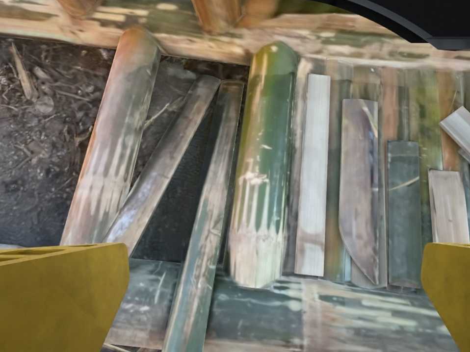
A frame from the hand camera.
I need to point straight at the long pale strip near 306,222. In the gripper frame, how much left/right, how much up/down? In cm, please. right: 7.3, down: 12.3
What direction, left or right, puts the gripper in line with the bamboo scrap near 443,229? right
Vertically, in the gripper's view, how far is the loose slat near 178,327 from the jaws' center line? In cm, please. down: 21.6
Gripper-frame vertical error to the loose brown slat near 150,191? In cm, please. down: 8.5
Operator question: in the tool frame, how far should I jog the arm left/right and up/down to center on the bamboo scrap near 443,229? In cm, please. right: 27.2, down: 13.3
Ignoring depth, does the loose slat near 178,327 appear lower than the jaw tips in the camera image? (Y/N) Y
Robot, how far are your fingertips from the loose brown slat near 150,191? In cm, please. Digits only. 40.3
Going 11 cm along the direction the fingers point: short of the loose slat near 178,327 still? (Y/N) Y
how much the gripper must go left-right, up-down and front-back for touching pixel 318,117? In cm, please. right: 10.0, up: 2.5, forward: 40.4
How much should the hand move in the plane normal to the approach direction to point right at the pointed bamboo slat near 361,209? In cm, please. right: 15.4, down: 10.5
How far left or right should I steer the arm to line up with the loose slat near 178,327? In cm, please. left: 9.4
